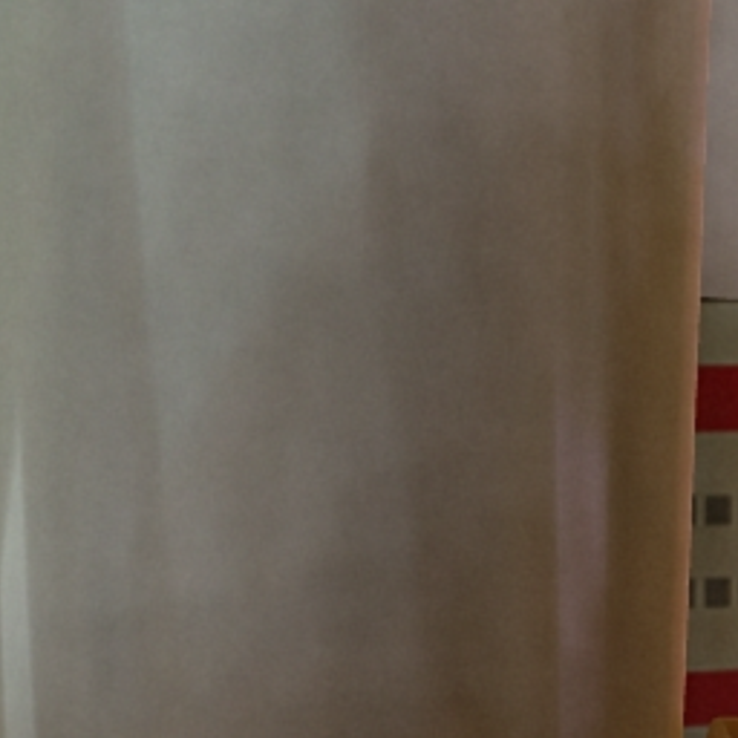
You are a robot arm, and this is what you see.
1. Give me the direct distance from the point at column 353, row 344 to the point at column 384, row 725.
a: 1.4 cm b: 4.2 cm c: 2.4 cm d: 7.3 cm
a
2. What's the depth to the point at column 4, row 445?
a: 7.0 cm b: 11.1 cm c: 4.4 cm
a
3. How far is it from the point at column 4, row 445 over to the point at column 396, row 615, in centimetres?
1.5 cm
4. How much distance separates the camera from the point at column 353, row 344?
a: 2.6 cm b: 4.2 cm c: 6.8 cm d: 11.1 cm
c
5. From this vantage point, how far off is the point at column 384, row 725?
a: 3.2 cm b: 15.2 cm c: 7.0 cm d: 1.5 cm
c
